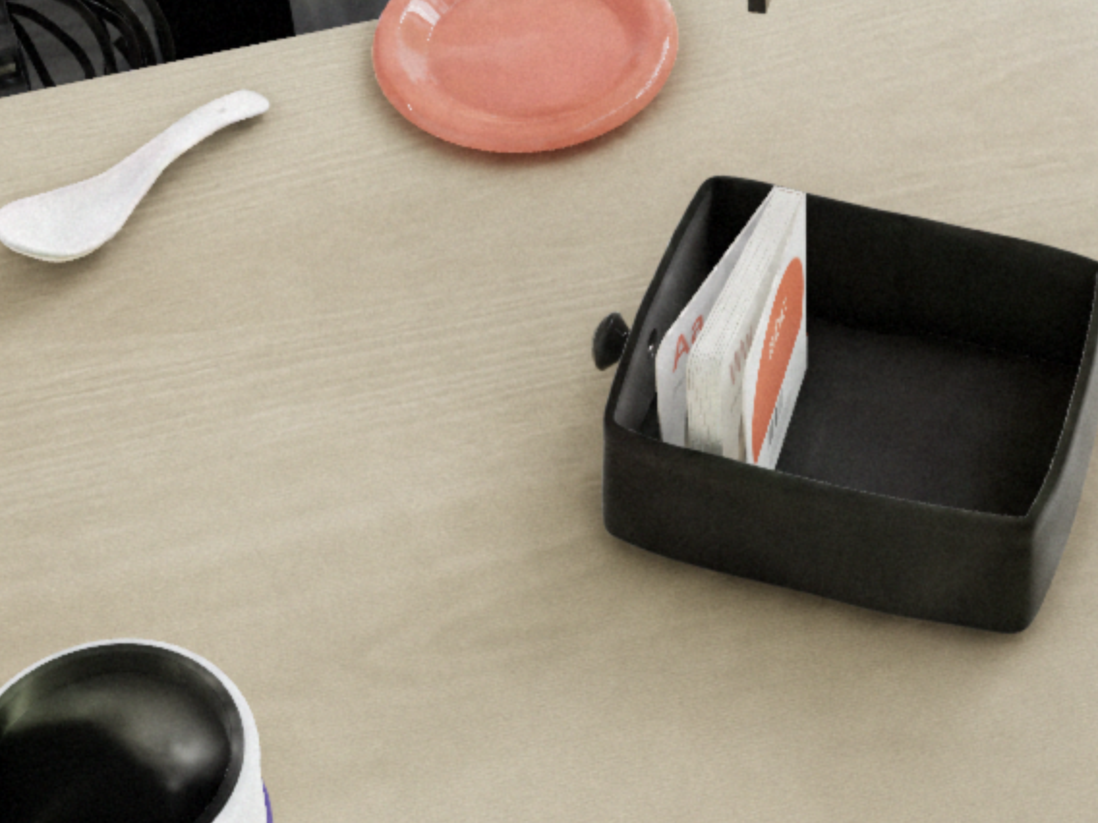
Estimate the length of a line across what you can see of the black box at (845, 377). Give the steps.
Physical size ≈ 15.4 cm
Edges: (798, 590), (883, 210)
Apparent size = √((883 - 798)² + (590 - 210)²) = 389 px
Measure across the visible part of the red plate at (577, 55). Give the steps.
Physical size ≈ 13.5 cm
Edges: (373, 44), (678, 44)
Apparent size = 678 - 373 = 305 px
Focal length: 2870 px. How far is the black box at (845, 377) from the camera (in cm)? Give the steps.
Depth = focal length · physical size / apparent size = 2870 · 15.4 / 389 = 113.6 cm
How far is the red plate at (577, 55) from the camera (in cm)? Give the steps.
Depth = focal length · physical size / apparent size = 2870 · 13.5 / 305 = 127.0 cm
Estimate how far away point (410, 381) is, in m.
1.15
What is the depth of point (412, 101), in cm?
124.1
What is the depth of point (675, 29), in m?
1.27
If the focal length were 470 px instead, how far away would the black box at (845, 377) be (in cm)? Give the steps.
Depth = focal length · physical size / apparent size = 470 · 15.4 / 389 = 18.6 cm
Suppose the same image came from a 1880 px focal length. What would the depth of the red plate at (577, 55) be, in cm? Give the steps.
Depth = focal length · physical size / apparent size = 1880 · 13.5 / 305 = 83.2 cm
